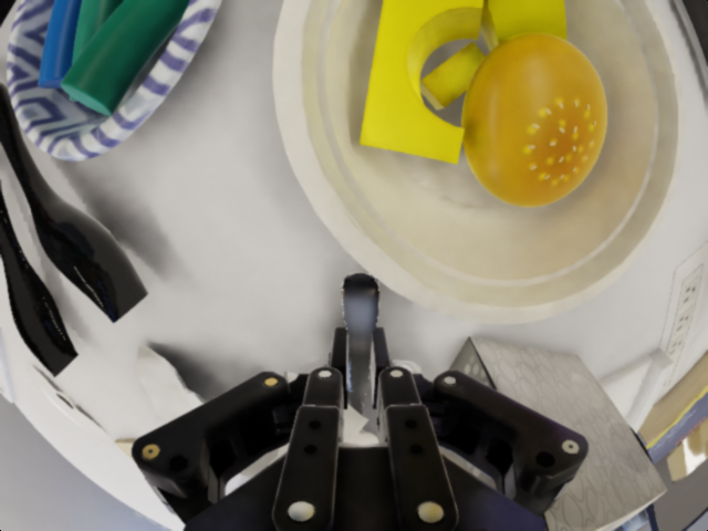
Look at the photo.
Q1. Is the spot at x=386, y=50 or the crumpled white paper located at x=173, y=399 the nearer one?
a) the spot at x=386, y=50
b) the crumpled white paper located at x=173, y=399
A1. a

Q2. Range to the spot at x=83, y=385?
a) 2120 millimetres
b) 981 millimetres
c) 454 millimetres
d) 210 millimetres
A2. d

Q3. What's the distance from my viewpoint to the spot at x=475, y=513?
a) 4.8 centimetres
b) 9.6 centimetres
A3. a

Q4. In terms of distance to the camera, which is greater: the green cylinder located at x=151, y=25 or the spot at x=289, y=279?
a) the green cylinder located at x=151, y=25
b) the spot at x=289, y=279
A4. b

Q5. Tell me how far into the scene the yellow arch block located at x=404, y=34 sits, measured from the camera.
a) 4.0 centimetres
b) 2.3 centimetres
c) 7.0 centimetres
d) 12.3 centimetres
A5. c

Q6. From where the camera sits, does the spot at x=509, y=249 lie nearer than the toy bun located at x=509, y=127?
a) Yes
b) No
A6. b

